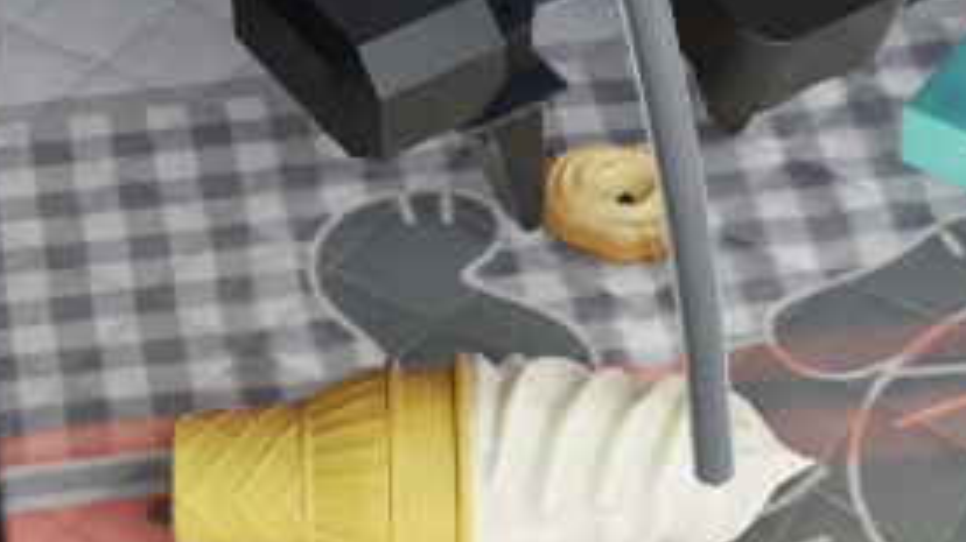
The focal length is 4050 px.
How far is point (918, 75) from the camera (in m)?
1.054
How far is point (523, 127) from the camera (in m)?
0.956
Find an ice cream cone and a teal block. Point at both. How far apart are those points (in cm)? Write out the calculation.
Ice cream cone: at (414, 445), depth ~ 88.7 cm
Teal block: at (939, 124), depth ~ 101.2 cm
Gap in the image plane ~ 14.6 cm
Depth gap = 101.2 - 88.7 = 12.5 cm
Distance = sqrt(gap in the image plane**2 + depth gap**2) = sqrt(14.6**2 + 12.5**2) = 19.2 cm
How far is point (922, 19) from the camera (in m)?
1.071
